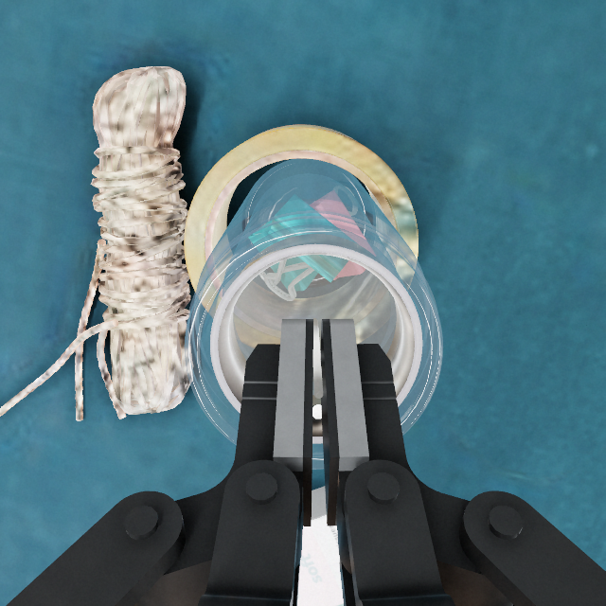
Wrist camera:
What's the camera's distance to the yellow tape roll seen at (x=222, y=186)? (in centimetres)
Roughly 26.9 centimetres.

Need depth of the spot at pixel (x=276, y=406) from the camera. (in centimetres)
Looks like 11.7 centimetres.

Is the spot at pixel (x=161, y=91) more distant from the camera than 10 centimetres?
Yes

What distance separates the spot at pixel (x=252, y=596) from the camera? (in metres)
The depth is 0.089 metres.

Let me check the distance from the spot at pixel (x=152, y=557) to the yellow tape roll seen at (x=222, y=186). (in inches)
My estimate is 7.7 inches.

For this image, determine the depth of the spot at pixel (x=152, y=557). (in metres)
Roughly 0.094 metres from the viewpoint.

